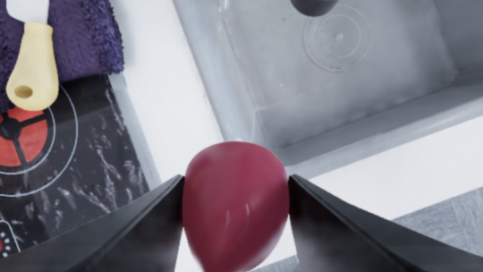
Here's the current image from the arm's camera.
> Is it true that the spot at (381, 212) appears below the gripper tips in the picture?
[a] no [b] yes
[b]
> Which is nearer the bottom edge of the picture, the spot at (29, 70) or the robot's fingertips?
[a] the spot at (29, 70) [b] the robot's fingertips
[b]
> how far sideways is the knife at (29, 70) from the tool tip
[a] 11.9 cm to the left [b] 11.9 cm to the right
[a]
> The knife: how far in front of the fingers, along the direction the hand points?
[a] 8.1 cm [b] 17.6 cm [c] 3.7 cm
[a]
